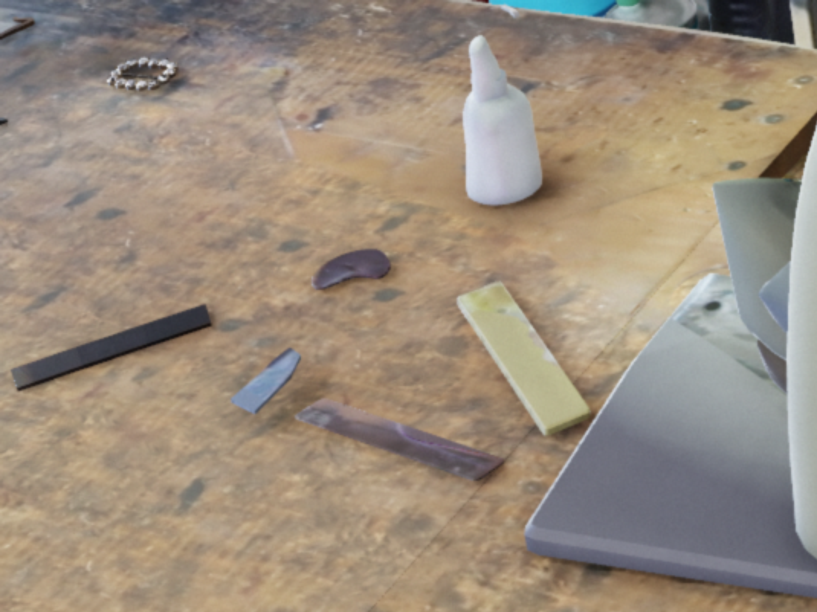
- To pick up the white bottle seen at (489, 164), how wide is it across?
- 0.03 m
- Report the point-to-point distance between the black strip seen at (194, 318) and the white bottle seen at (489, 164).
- 0.13 m
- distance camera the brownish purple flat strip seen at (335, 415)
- 1.16 m
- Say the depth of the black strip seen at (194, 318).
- 1.23 m
